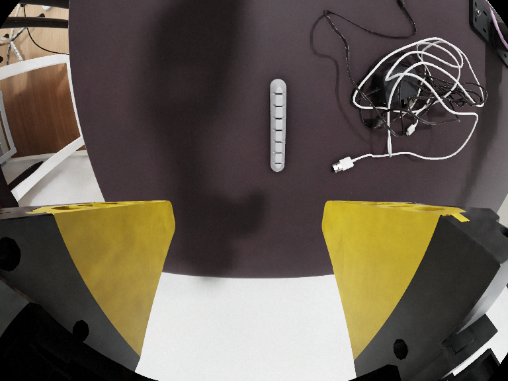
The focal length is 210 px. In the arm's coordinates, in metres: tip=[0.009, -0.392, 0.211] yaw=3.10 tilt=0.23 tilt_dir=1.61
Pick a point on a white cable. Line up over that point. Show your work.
White cable: pixel (344, 166)
Going straight down, the gripper lands at: (249, 113)
Gap right in the image ~ 0.135 m
Gap up in the image ~ -0.066 m
Image right, in the arm's axes = (cos(yaw), sin(yaw)) = (cos(3.10), sin(3.10)) = (-0.999, 0.042)
Image up, in the arm's axes = (-sin(yaw), cos(yaw)) = (-0.042, -0.999)
Move = gap right * image right + gap up * image up = 0.135 * (-0.999, 0.042) + (-0.066) * (-0.042, -0.999) = (-0.132, 0.072) m
Goal = tip + move = (0.009, -0.392) + (-0.132, 0.072) = (-0.123, -0.320) m
Distance to move = sqrt((-0.132)**2 + 0.072**2) = 0.150 m
Lined up before moving (within 0.02 m)? 0.150 >= 0.02, so no
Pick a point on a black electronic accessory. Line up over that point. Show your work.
Black electronic accessory: pixel (381, 91)
Going straight down, the gripper lands at: (249, 113)
Gap right in the image ~ 0.167 m
Gap up in the image ~ 0.047 m
Image right, in the arm's axes = (cos(yaw), sin(yaw)) = (cos(3.10), sin(3.10)) = (-0.999, 0.042)
Image up, in the arm's axes = (-sin(yaw), cos(yaw)) = (-0.042, -0.999)
Move = gap right * image right + gap up * image up = 0.167 * (-0.999, 0.042) + 0.047 * (-0.042, -0.999) = (-0.169, -0.040) m
Goal = tip + move = (0.009, -0.392) + (-0.169, -0.040) = (-0.160, -0.432) m
Distance to move = sqrt((-0.169)**2 + (-0.040)**2) = 0.174 m
Lined up before moving (within 0.02 m)? 0.174 >= 0.02, so no
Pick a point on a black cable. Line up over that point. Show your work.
Black cable: pixel (458, 100)
Going straight down, the gripper lands at: (249, 113)
Gap right in the image ~ 0.277 m
Gap up in the image ~ 0.069 m
Image right, in the arm's axes = (cos(yaw), sin(yaw)) = (cos(3.10), sin(3.10)) = (-0.999, 0.042)
Image up, in the arm's axes = (-sin(yaw), cos(yaw)) = (-0.042, -0.999)
Move = gap right * image right + gap up * image up = 0.277 * (-0.999, 0.042) + 0.069 * (-0.042, -0.999) = (-0.280, -0.057) m
Goal = tip + move = (0.009, -0.392) + (-0.280, -0.057) = (-0.271, -0.449) m
Distance to move = sqrt((-0.280)**2 + (-0.057)**2) = 0.286 m
Lined up before moving (within 0.02 m)? 0.286 >= 0.02, so no
